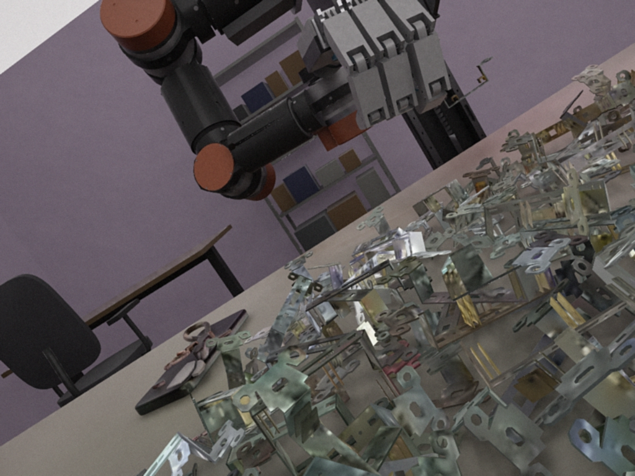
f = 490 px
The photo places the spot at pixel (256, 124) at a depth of 804 millimetres.
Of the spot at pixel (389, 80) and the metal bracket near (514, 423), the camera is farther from the spot at pixel (389, 80).
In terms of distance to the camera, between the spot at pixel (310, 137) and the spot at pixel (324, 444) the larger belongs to the spot at pixel (310, 137).
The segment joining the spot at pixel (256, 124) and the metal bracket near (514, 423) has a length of 701 millimetres.
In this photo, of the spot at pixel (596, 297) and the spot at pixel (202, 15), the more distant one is the spot at pixel (202, 15).
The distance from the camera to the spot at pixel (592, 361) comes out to 145 millimetres.
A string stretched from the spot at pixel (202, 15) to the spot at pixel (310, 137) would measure 313 millimetres.
